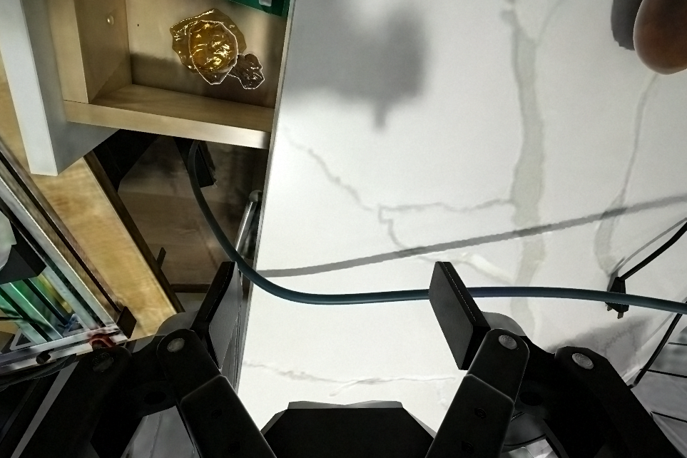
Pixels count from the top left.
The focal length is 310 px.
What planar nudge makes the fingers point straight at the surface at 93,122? Left by 203 mm and up by 32 mm
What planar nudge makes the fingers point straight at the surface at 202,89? Left by 147 mm and up by 43 mm
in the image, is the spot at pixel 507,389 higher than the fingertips No
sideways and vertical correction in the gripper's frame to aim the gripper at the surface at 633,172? Right by 283 mm and down by 14 mm
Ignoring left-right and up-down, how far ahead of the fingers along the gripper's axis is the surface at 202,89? 266 mm
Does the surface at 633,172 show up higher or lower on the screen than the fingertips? Higher
